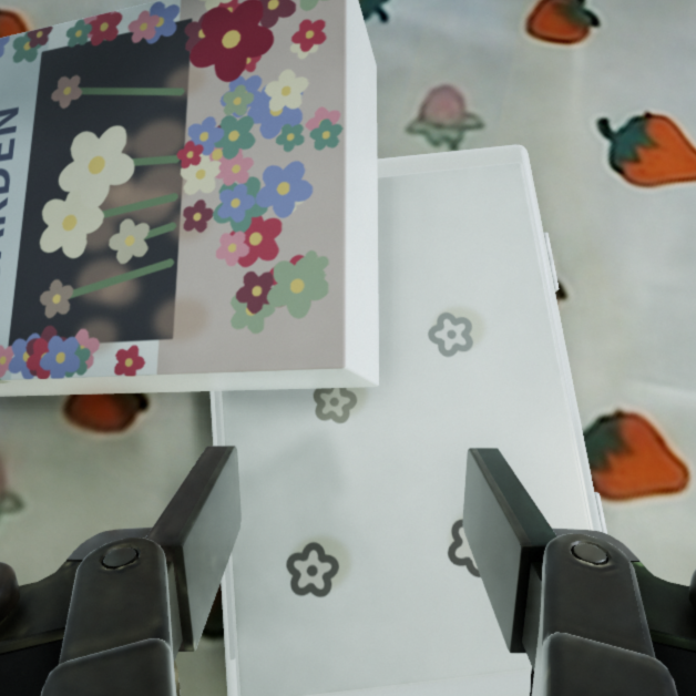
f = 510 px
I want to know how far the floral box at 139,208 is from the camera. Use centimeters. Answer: 15.2
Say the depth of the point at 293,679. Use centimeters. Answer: 16.5
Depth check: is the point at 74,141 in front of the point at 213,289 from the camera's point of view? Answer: No
